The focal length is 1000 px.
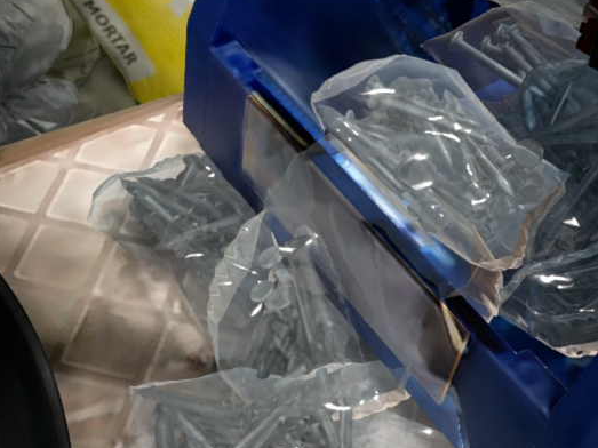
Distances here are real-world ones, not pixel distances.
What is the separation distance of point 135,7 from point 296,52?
3.874 ft

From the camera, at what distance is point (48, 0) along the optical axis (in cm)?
136.1

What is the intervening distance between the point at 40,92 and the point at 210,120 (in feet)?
3.852

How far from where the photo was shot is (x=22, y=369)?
205 millimetres

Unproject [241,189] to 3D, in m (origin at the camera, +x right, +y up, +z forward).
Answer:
(-0.016, 0.010, 0.274)

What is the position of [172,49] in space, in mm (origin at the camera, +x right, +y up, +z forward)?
(-184, 253, 1445)

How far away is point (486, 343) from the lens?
0.669ft

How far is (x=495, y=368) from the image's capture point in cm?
20.3

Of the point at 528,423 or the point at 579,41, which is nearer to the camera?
the point at 579,41

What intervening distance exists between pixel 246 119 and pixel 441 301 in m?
0.075

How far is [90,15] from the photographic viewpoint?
1.428 m

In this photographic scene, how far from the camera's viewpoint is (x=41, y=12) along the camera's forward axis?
1.343m

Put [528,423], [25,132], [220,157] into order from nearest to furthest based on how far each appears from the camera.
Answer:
[528,423] → [220,157] → [25,132]

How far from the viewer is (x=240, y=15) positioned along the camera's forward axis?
0.259 metres

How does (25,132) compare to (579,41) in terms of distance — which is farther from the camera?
(25,132)

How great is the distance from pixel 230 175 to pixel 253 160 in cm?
2.0

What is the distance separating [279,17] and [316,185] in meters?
0.057

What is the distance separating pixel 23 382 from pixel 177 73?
1.289 metres

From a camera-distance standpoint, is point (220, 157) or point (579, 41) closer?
point (579, 41)

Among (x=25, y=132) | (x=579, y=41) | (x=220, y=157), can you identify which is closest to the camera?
(x=579, y=41)

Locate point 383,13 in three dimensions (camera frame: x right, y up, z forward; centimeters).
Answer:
(2.5, 6.2, 29.3)

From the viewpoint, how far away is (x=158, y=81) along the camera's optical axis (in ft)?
4.867

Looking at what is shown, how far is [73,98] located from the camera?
4.740 feet
